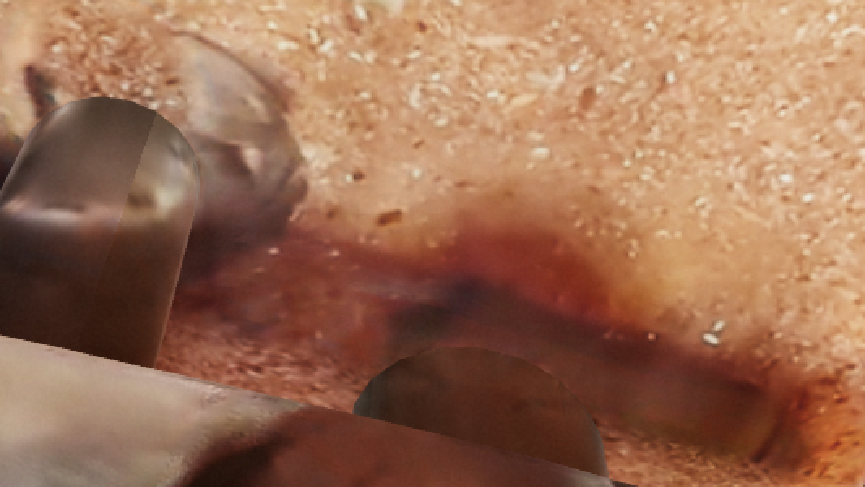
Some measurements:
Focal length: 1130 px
- Is the spot at <81, 327> sitting left or right of the fingertips?
(A) right
(B) left
- B
- how far forward along the gripper's axis is the spot at <81, 327> relative to the finger tips
(A) 66 cm
(B) 33 cm
- B
